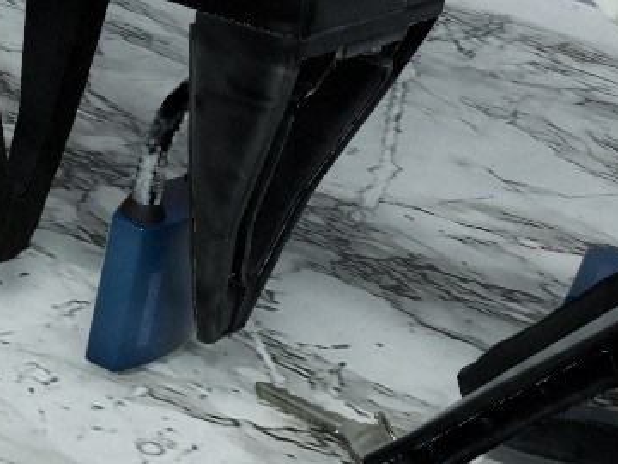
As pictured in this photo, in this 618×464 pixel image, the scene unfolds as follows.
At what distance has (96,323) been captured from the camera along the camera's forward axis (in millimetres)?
371

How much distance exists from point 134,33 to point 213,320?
243 millimetres

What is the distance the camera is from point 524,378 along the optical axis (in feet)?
1.00

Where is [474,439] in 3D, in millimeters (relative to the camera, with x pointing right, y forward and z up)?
(30, 323, -37)

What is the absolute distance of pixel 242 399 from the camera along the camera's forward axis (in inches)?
14.86

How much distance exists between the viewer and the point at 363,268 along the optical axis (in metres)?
0.45

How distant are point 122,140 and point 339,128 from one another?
14.8 centimetres

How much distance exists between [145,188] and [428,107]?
22.9 centimetres

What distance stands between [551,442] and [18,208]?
0.12 m

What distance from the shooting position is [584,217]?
51.8cm

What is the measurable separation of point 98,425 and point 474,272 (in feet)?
0.47

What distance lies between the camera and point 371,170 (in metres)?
0.52

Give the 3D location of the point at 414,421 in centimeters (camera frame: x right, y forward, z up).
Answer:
(2.3, 38.6, -4.1)

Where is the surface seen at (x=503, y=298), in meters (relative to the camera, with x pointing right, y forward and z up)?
(0.049, 0.455, -0.017)

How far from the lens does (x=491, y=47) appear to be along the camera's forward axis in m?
0.65

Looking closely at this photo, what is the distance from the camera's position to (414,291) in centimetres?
44.7

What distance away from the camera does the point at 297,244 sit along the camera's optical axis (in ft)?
1.50
